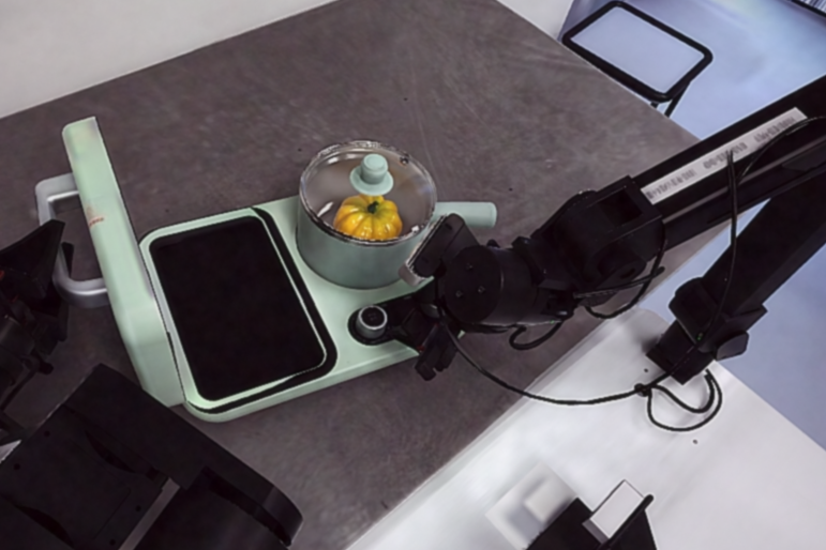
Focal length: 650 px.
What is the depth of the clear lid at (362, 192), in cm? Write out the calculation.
Actual span ≈ 15.5 cm
Endpoints: (302, 192), (435, 192)
Span in pixels = 435 - 302 = 133 px
Distance = focal length * actual span / span in pixels = 650 * 15.5 / 133 = 75.8 cm
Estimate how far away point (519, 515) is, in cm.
69.0
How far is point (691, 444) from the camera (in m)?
0.761
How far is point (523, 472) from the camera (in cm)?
72.0
